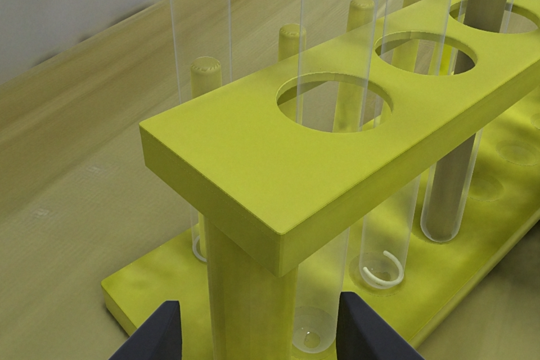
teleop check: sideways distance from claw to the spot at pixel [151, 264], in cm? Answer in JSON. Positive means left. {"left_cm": 3.5}
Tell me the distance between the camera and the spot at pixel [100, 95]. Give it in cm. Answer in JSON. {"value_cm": 27.9}
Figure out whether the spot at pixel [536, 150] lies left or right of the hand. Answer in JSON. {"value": "right"}
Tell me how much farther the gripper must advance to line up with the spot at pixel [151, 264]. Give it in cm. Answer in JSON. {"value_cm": 5.3}
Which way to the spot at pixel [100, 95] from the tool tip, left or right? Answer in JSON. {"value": "left"}
